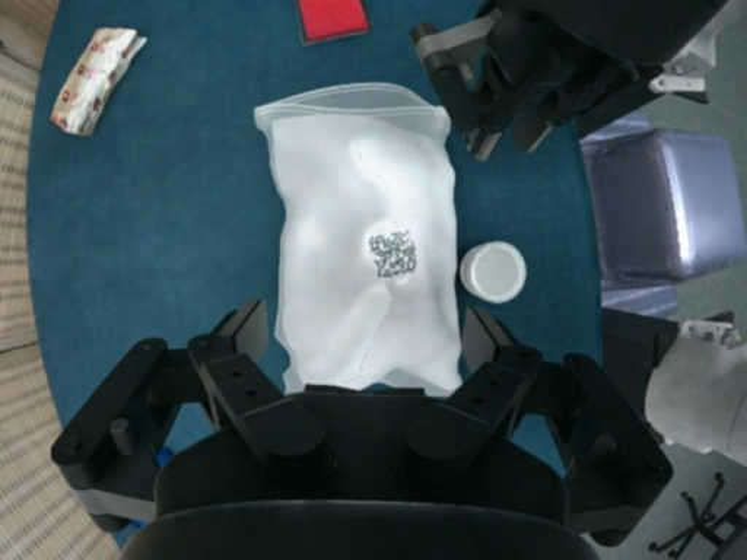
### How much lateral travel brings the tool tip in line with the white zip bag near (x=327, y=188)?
0.029 m left, approximately.

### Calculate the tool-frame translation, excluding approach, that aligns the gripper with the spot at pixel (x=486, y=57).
To center the spot at pixel (x=486, y=57) on the tool axis, the gripper moves 0.057 m right and 0.121 m up.

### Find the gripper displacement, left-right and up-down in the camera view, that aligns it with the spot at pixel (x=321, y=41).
About 0.050 m left and 0.208 m up.

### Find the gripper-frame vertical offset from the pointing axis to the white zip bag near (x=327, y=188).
A correction of 0.049 m up.

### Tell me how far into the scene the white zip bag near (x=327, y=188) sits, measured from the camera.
The white zip bag near (x=327, y=188) sits about 0.254 m away.

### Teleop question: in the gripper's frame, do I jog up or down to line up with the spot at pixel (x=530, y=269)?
For pointing at the spot at pixel (x=530, y=269), the required vertical shift in the tool frame is down.

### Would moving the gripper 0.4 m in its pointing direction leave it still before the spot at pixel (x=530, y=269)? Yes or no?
No

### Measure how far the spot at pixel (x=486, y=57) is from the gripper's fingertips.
roughly 0.136 m

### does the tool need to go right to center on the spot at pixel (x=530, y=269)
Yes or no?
Yes

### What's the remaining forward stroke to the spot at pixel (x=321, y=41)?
0.238 m in the pointing direction.

